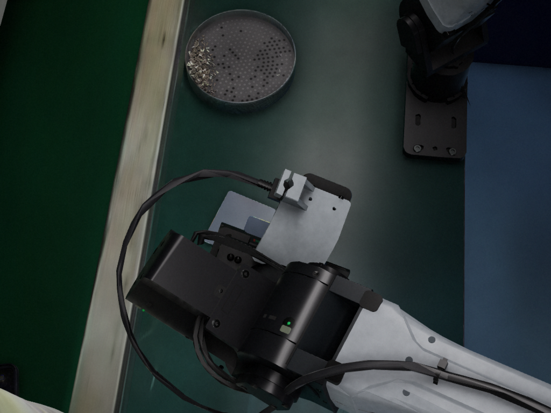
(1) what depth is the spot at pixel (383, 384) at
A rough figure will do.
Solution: The depth is 48 centimeters.
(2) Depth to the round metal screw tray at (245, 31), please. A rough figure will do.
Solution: Estimated at 103 centimeters.
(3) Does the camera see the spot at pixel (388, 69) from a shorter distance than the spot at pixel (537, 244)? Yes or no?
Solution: Yes.
